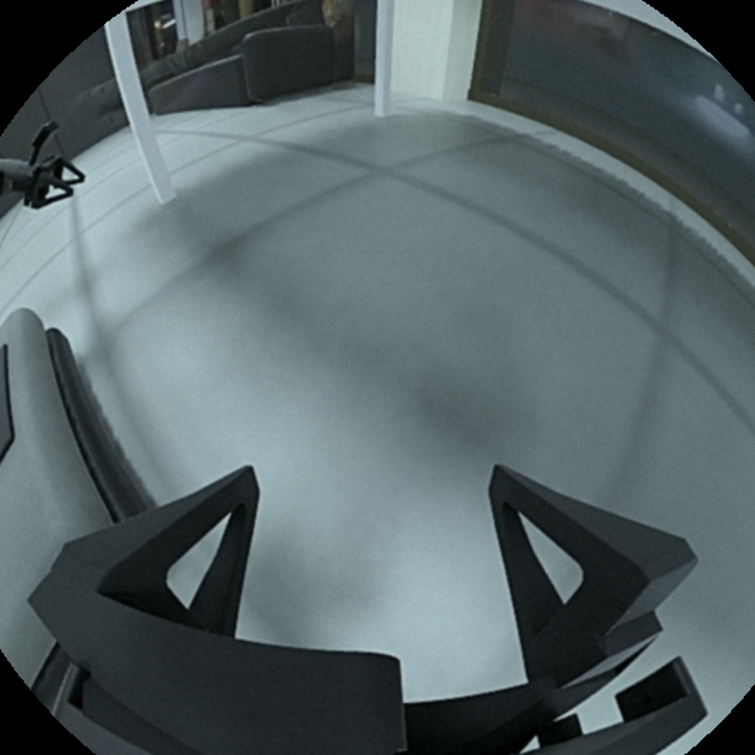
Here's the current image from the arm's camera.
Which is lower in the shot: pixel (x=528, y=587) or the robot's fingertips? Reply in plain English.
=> In the shot, pixel (x=528, y=587) appears lower than the robot's fingertips.
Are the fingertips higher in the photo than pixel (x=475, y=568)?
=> Yes.
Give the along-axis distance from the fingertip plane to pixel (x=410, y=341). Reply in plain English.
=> 341 mm in the pointing direction.
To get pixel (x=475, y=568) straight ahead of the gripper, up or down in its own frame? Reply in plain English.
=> Move the gripper down.
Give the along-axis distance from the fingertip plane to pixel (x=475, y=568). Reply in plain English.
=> 100 mm in the pointing direction.
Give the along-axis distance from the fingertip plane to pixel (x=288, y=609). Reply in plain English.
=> 65 mm in the pointing direction.
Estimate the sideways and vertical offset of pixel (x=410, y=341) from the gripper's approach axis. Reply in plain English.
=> You'd move 49 mm to the right and 48 mm down.
